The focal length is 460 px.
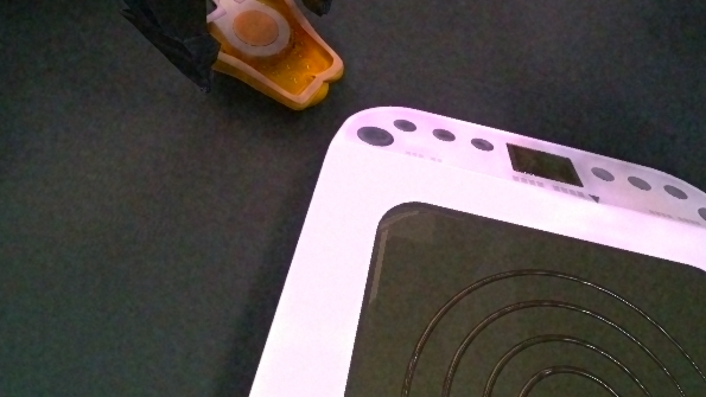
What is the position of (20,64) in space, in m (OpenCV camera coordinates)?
(-0.132, -0.054, 0.194)

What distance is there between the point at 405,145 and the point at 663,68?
0.208m

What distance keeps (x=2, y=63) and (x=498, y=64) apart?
222 mm

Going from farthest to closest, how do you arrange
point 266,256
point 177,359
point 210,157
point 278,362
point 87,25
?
point 87,25
point 210,157
point 266,256
point 177,359
point 278,362

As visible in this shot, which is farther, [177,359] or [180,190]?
[180,190]

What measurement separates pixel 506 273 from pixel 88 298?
12.3 cm

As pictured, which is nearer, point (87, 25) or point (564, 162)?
point (564, 162)

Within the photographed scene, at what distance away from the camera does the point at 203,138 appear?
0.603 feet

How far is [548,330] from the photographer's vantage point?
0.385 ft

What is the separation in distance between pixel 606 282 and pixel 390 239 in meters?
0.065

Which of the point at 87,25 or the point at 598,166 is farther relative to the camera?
the point at 87,25

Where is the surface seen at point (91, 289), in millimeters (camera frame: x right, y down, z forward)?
(-78, 27, 145)

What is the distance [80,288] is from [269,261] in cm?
5.6

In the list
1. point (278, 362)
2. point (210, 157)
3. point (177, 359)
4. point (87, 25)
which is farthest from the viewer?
point (87, 25)

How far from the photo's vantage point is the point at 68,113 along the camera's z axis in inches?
7.19

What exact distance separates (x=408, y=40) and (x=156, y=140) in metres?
0.134

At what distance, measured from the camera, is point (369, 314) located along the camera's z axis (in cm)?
11.5

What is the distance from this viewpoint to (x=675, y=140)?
221 millimetres

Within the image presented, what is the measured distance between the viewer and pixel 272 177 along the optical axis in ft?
0.581

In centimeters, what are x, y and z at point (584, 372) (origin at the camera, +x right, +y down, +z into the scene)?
(5.9, 4.4, 11.2)

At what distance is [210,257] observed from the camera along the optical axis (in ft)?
0.510

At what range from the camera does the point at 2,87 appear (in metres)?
0.186

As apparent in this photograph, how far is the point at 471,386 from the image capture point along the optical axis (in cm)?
10.7
